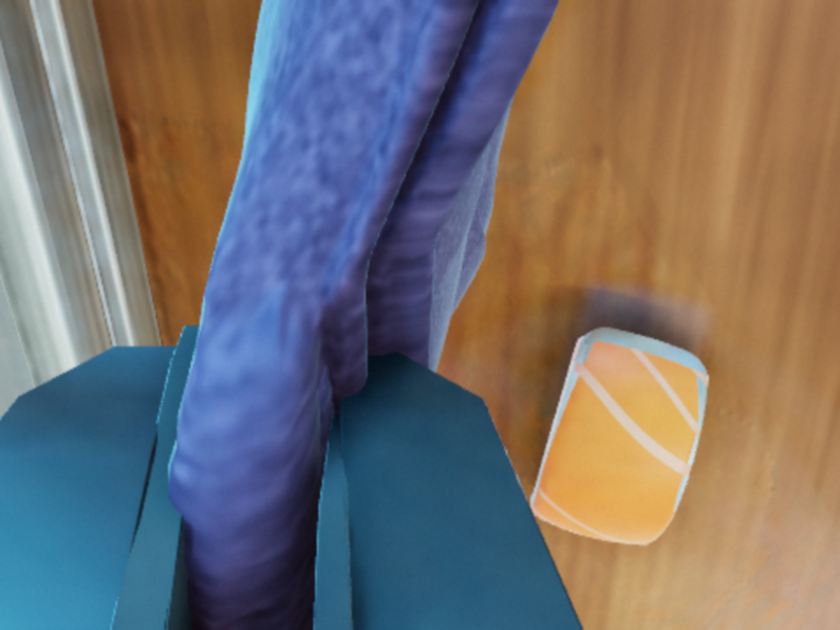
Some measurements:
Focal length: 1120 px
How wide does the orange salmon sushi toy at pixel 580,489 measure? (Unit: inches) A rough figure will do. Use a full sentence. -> The orange salmon sushi toy at pixel 580,489 is approximately 1 inch in width.
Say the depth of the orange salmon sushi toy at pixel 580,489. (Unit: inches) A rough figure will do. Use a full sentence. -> In this image, the depth of the orange salmon sushi toy at pixel 580,489 is roughly 9 inches.
